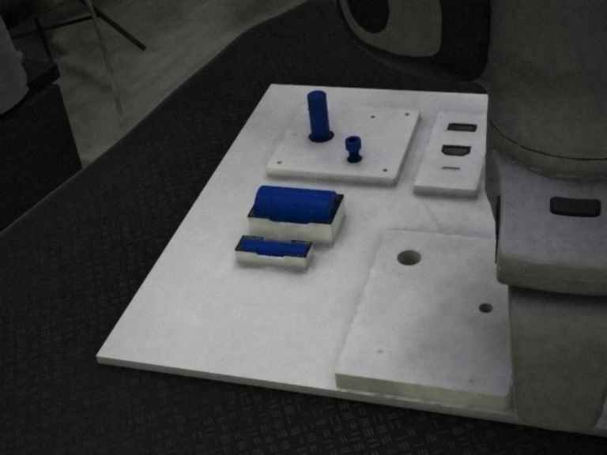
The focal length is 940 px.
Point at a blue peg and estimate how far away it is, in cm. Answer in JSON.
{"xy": [320, 99], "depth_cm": 78.5}
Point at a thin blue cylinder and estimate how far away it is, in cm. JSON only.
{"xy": [248, 246], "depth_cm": 68.9}
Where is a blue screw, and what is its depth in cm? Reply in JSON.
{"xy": [352, 142], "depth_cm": 76.5}
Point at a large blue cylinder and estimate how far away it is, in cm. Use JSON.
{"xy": [268, 202], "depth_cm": 70.5}
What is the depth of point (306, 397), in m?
0.591
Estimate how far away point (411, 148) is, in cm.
80.0
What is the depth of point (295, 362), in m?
0.607
